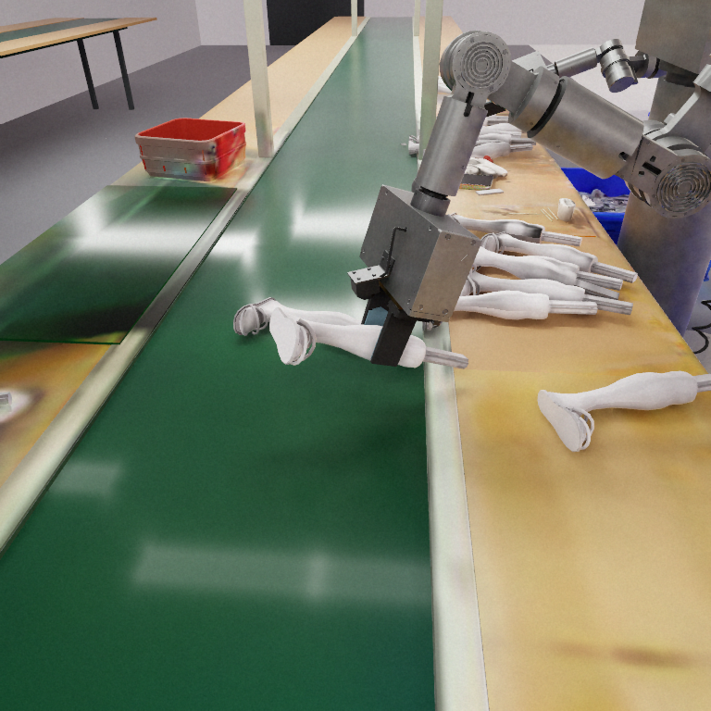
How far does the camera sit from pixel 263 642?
17.47 inches

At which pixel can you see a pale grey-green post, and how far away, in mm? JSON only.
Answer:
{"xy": [432, 52], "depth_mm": 1346}

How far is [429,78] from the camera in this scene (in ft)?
4.52

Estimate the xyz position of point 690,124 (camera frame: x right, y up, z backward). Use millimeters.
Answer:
(347, 239, -613)

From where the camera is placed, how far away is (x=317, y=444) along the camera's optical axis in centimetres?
62.4

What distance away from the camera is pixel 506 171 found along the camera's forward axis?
4.436 ft

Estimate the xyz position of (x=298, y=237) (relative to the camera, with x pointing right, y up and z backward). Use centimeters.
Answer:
(-10.5, 21.8, -109.3)

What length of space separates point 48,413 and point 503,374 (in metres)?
0.53

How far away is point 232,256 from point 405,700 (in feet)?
2.56

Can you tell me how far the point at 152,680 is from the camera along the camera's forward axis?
42.1 centimetres

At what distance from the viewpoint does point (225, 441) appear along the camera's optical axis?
24.82 inches

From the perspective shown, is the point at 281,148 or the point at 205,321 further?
the point at 281,148

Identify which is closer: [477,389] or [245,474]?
[245,474]

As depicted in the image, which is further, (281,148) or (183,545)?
(281,148)

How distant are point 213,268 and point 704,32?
2.559 ft

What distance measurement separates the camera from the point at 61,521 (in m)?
0.54

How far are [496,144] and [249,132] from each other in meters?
0.73

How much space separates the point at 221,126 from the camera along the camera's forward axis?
57.58 inches
